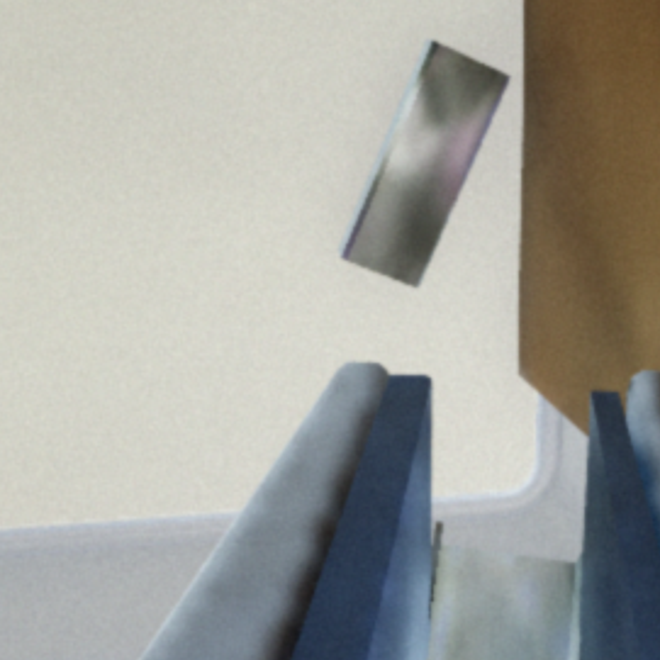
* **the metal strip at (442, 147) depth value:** 15 centimetres.
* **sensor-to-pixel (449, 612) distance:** 8 centimetres.
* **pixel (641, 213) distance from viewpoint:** 12 centimetres.
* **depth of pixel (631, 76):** 12 centimetres.
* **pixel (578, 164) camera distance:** 14 centimetres.
